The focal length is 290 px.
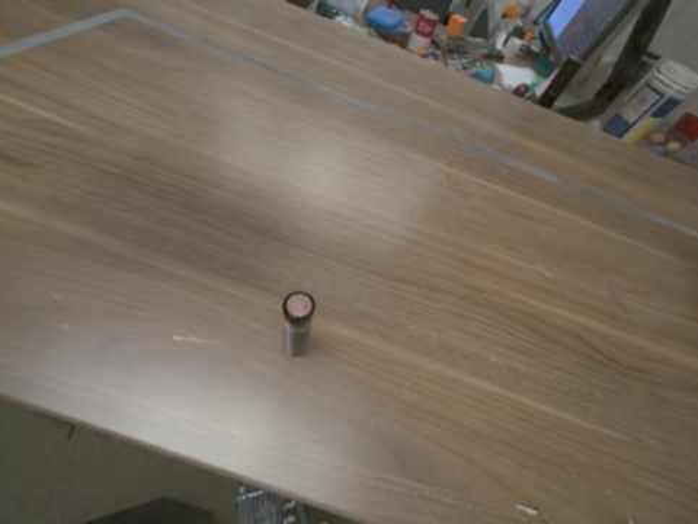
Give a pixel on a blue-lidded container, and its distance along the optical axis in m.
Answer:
[387,18], 0.820 m

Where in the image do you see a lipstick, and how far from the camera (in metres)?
(294, 309), 0.169 metres

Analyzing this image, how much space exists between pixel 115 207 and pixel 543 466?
41.5 cm

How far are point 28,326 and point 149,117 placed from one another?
246mm

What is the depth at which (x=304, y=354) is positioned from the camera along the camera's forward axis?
230 mm

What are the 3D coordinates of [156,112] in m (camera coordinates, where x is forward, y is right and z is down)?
(0.353, -0.217, -0.171)

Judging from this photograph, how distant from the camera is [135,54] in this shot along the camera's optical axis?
408 millimetres

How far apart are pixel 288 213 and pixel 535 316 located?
27.9cm

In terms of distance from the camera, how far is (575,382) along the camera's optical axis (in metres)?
0.254

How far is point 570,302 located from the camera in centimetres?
30.6

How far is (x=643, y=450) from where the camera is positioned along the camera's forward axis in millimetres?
230

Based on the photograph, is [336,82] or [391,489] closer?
[391,489]

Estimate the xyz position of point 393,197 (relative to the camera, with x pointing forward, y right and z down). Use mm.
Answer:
(347, 57, -78)

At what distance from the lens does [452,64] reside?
2.928 ft

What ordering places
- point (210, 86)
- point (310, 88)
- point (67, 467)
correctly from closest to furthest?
point (210, 86)
point (310, 88)
point (67, 467)

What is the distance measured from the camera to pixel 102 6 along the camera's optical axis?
0.458 meters

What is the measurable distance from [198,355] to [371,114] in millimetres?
394

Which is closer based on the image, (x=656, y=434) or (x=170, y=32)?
(x=656, y=434)

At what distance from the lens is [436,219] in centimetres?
34.0
